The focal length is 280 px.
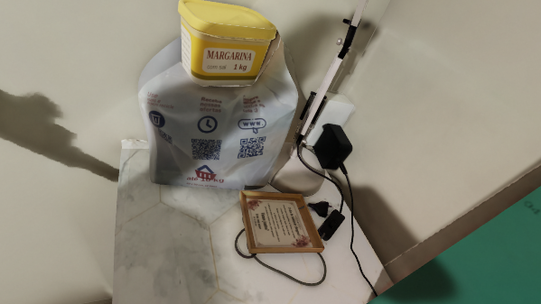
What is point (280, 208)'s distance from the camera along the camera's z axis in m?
0.539

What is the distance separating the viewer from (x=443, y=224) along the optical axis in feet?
1.379

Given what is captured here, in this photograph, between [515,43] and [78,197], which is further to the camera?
[78,197]

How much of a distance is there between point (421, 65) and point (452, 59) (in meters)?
0.051

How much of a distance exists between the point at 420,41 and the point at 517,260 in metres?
0.343

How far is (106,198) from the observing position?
629 mm

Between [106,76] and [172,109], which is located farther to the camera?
[106,76]

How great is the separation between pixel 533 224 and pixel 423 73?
26.5cm

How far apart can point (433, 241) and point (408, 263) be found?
0.065 metres

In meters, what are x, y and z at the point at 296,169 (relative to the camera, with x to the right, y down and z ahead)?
(0.055, 0.040, 0.612)

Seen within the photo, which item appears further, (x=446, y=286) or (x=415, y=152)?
(x=415, y=152)

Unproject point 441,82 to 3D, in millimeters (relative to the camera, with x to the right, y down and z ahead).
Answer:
(257, -104, 435)

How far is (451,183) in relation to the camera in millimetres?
413

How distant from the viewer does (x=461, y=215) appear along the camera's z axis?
39.8cm

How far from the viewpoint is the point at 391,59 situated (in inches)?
20.58

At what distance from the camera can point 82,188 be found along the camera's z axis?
1.930 feet

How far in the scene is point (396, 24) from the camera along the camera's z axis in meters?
0.517

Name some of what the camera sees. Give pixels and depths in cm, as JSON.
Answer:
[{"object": "black power adapter", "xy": [337, 148], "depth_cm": 57.6}, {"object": "black cord switch", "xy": [328, 227], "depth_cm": 52.3}, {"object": "desk lamp", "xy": [281, 179], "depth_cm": 57.4}, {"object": "white printed plastic bag", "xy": [178, 115], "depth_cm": 37.6}, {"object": "yellow margarine tub", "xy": [240, 64], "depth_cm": 41.3}, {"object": "box lid", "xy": [282, 233], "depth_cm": 49.1}]
